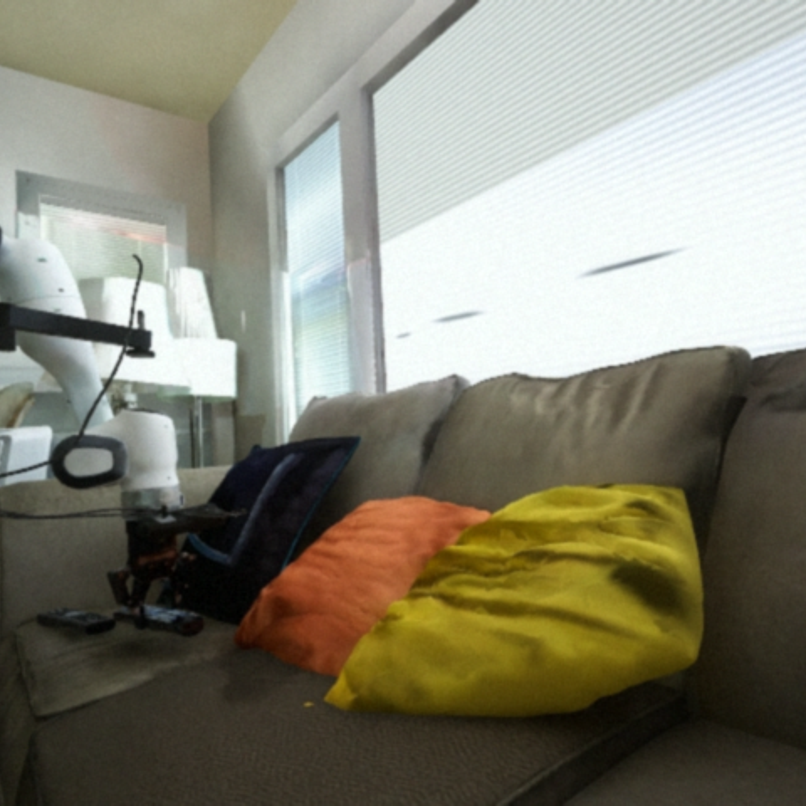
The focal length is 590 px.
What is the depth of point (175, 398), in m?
2.550
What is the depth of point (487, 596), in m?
0.632
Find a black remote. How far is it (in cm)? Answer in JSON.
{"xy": [165, 617], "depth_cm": 93.1}
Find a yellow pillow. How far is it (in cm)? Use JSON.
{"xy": [598, 556], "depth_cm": 61.4}
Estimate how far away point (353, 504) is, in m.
1.208
